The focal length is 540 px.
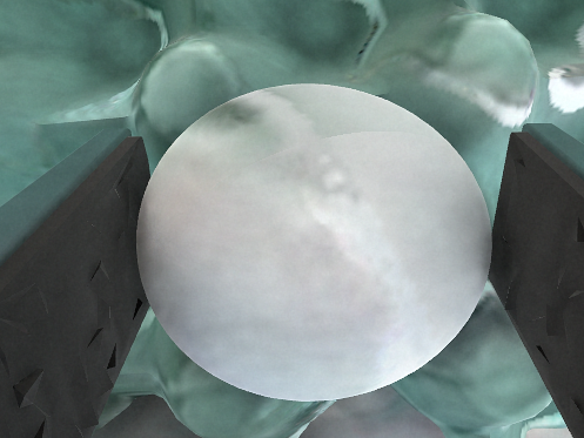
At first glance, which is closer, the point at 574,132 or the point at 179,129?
the point at 179,129

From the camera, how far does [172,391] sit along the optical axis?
8.9 cm

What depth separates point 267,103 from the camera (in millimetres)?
64

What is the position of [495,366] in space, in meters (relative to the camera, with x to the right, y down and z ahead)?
(0.032, 0.023, 0.086)

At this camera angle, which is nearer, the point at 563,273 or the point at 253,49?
the point at 563,273

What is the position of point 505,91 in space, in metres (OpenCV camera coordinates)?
(0.033, -0.020, 0.085)

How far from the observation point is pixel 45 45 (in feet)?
0.389

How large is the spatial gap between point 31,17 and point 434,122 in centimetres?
8.8

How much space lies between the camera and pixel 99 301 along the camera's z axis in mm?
61

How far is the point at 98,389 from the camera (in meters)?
0.061

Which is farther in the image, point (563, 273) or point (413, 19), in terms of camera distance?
point (413, 19)

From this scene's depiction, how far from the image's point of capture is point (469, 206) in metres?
0.068

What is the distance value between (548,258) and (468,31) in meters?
0.041

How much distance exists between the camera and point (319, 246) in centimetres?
5.5

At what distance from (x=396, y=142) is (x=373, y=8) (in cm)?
6.9

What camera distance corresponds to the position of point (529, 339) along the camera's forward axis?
0.069m

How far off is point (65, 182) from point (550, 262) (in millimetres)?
56
